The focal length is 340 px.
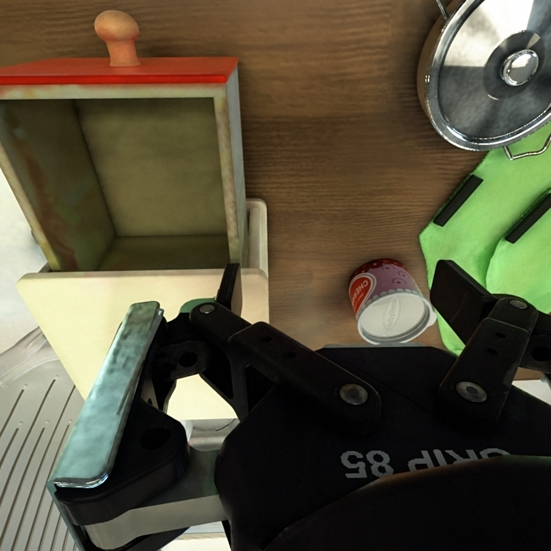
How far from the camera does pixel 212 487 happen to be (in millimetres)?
67

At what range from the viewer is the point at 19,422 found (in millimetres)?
639

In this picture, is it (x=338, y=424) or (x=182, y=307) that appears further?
(x=182, y=307)

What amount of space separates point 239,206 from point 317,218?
109 mm

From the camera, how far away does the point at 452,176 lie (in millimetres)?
276

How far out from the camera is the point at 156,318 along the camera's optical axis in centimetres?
10.0

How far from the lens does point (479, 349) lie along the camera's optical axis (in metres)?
0.085

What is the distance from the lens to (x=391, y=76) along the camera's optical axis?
23.1 cm

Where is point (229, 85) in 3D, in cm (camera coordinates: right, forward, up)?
(-2.2, 16.2, 9.2)

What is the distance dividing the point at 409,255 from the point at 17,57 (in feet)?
1.103

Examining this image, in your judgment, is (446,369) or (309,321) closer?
(446,369)

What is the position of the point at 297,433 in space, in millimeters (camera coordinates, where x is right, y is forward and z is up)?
(5, 71, -33)

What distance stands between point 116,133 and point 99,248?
83 millimetres

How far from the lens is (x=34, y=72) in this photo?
0.152 metres

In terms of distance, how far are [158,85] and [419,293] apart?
24.7 cm

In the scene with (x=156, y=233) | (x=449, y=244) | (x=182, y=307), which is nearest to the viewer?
(x=182, y=307)

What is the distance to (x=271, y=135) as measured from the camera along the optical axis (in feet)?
0.828
